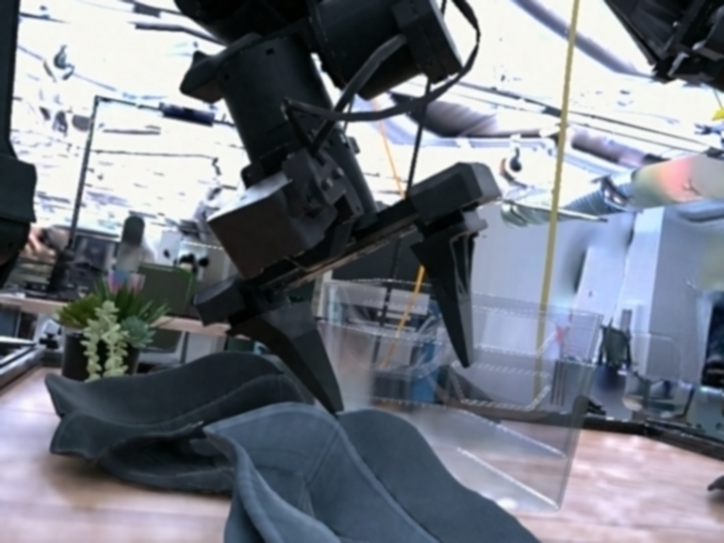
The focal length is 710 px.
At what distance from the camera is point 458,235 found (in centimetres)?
34.9

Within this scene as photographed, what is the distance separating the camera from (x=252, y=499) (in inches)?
9.84

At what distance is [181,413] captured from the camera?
0.535 m

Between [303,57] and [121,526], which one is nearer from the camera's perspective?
[121,526]

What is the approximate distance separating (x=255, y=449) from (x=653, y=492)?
471 millimetres

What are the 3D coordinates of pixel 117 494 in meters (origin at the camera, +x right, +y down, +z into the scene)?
(-0.132, 0.120, 0.385)

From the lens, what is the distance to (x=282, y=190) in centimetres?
31.9

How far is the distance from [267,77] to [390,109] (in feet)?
0.269

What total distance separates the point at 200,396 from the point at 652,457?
0.573 meters

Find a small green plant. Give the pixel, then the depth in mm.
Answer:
(121, 308), 742 mm

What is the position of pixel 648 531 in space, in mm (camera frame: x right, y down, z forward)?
(193, 176, 483)

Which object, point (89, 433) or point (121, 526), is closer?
point (121, 526)

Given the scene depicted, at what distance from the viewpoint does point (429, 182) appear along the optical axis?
0.352 metres

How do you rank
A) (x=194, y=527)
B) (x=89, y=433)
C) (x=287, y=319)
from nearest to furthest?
(x=194, y=527), (x=287, y=319), (x=89, y=433)

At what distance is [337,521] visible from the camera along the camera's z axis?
32.6 cm

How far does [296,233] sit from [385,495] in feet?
0.433

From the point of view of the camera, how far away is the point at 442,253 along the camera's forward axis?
0.355 m

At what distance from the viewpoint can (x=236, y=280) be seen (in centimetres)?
40.2
